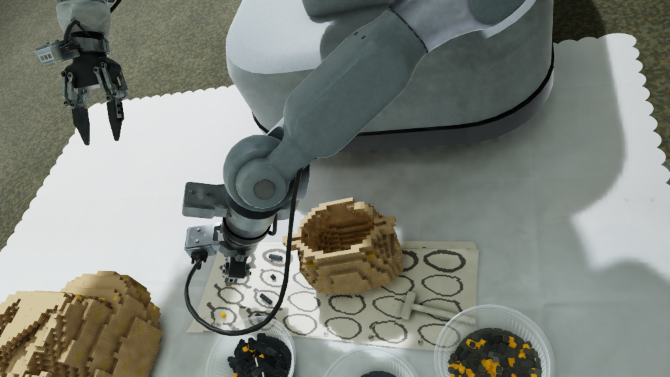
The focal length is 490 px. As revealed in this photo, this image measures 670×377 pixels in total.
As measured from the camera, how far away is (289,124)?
56.8 centimetres

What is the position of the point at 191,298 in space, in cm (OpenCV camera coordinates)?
(-26.6, 20.4, 90.4)

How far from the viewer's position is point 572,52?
0.958m

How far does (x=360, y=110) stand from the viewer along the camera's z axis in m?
0.559

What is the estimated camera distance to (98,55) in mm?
756

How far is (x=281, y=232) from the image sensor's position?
0.927m

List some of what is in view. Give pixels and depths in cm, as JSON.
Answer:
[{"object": "clear bowl", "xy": [479, 321], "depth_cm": 68.4}]

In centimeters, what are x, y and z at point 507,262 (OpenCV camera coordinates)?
(26.6, 11.3, 75.4)

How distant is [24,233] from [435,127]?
1.002m

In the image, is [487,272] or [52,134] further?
[52,134]

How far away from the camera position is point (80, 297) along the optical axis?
0.745 meters

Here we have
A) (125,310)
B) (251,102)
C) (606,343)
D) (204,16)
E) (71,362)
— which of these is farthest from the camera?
(204,16)

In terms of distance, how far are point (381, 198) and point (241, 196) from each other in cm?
37.4

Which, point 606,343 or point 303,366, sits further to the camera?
point 303,366

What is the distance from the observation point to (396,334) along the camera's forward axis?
0.740 metres

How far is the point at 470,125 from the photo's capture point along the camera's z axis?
2.643 ft

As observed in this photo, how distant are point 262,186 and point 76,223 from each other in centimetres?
76.7

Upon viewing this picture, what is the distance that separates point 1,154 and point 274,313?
128.6 centimetres
